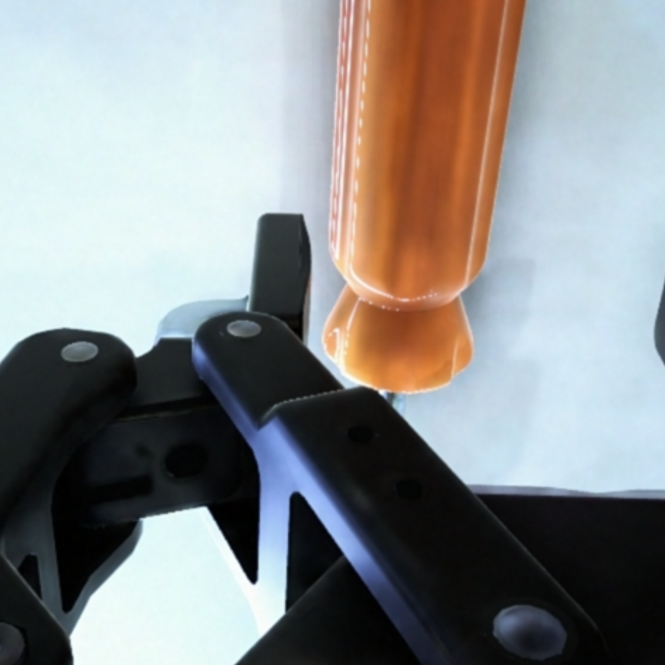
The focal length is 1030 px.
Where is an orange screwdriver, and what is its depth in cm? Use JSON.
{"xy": [396, 74], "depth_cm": 16.4}
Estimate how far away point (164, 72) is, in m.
0.201
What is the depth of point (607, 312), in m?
0.217
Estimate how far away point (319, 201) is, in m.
0.211
